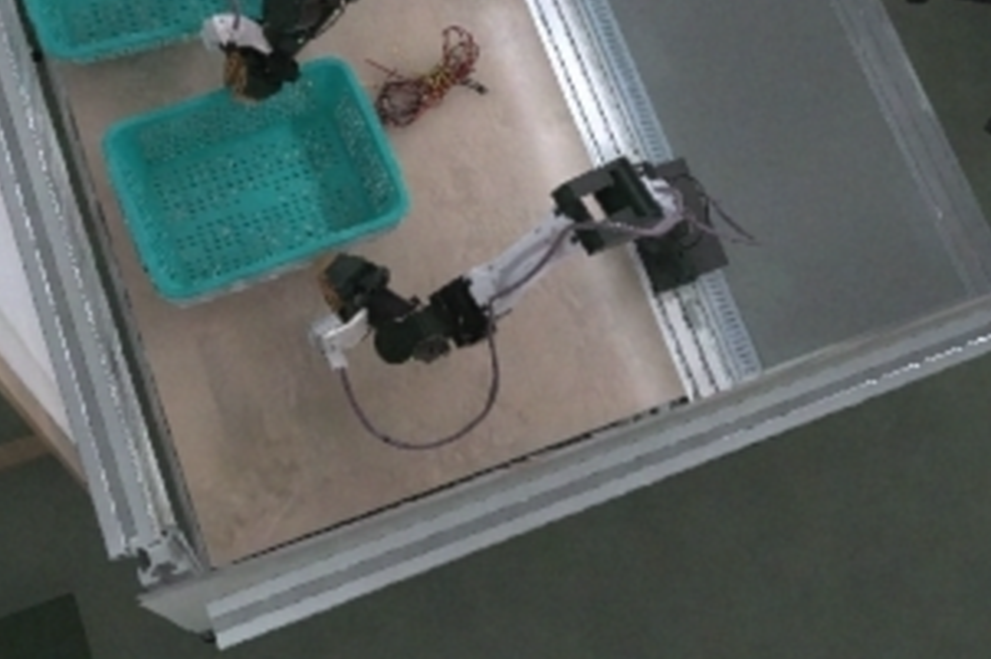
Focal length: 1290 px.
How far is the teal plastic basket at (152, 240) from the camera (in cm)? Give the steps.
Physical size ~ 36.0 cm
Edges: (124, 220), (381, 127)
Size in the image = sqrt((381 - 124)**2 + (220 - 127)**2) = 273 px
Depth = focal length * physical size / size in the image = 1290 * 36.0 / 273 = 170.1 cm
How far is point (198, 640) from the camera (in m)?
2.356
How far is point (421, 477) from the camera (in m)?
1.775
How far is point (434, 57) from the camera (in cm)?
197.4
